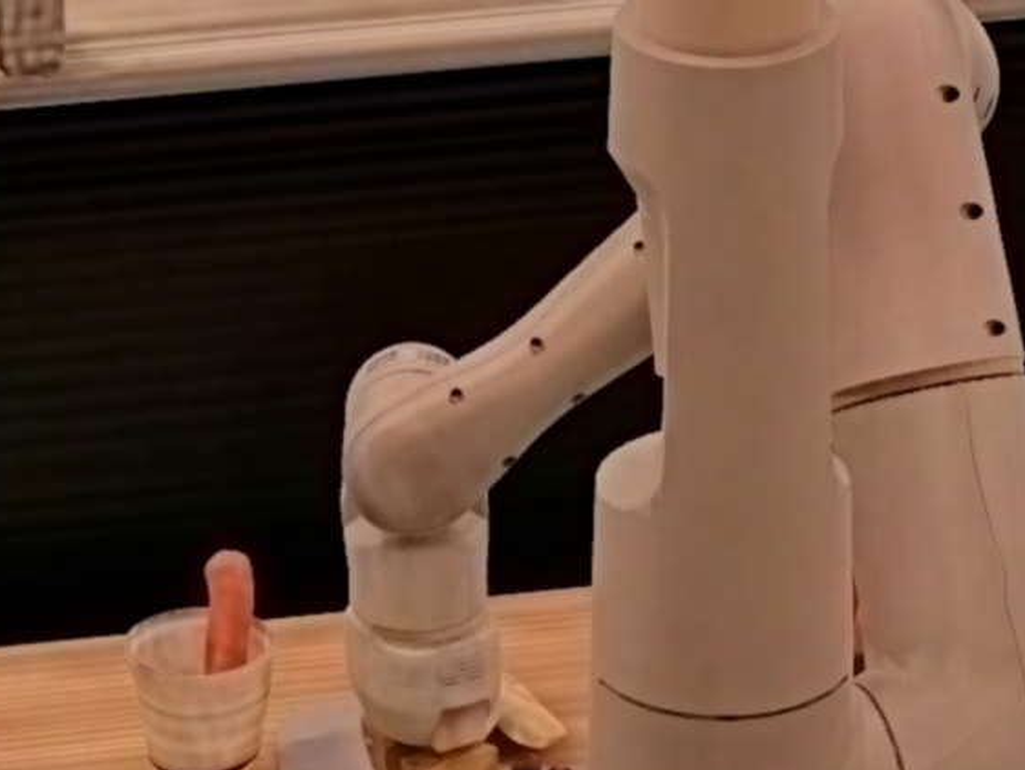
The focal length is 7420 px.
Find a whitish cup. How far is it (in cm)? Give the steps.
Location: (198, 734)
Endpoints: (144, 723), (268, 695)
Size in the image = sqrt((268 - 144)^2 + (723 - 695)^2) = 127 px
True size: about 7.9 cm
Depth = focal length * true size / size in the image = 7420 * 7.9 / 127 = 461.6 cm
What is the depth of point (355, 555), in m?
4.314
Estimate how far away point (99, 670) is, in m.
4.833
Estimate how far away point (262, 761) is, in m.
4.717
